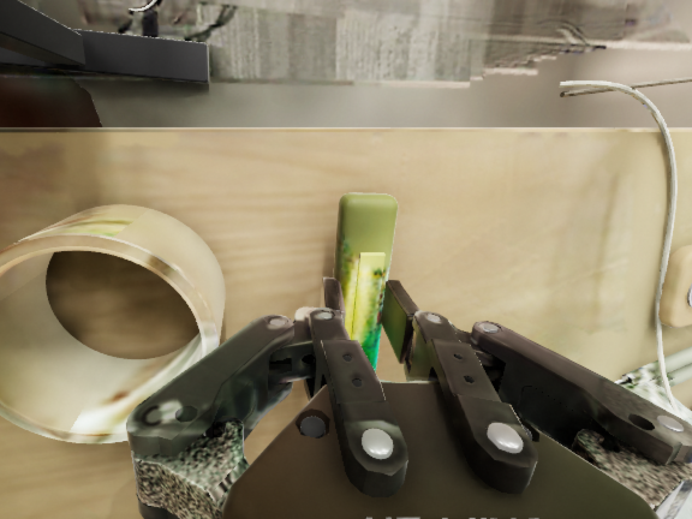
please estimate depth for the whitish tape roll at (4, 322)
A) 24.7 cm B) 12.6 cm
B
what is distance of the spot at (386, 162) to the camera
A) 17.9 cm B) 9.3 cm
A
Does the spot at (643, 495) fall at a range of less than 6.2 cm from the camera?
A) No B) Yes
A
